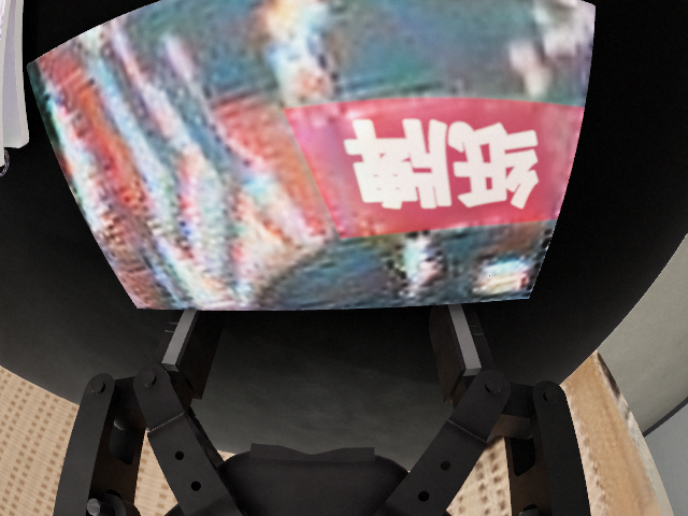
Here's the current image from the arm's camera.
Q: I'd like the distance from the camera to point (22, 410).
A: 14.6 inches
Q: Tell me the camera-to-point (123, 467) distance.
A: 2.8 inches
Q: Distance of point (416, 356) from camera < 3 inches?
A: no
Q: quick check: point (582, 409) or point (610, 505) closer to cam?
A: point (610, 505)
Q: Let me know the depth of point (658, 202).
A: 3.9 inches
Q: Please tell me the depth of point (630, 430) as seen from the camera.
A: 5.7 inches
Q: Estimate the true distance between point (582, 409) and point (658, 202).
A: 7.0 inches
